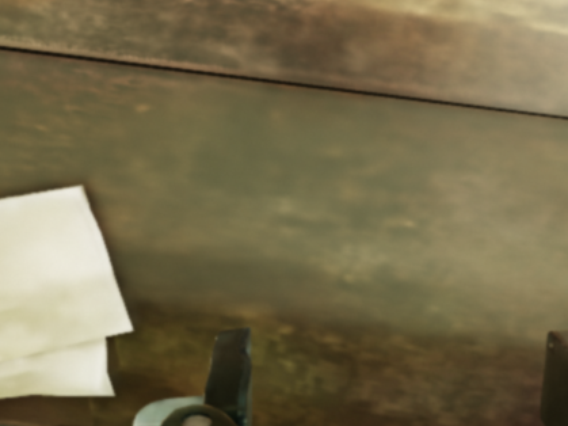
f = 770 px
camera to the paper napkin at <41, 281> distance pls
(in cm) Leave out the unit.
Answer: 41.8
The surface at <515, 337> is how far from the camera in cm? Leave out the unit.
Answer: 41.9
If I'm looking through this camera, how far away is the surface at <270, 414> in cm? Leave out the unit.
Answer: 44.4
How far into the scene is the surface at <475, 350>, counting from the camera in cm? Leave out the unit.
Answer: 42.3
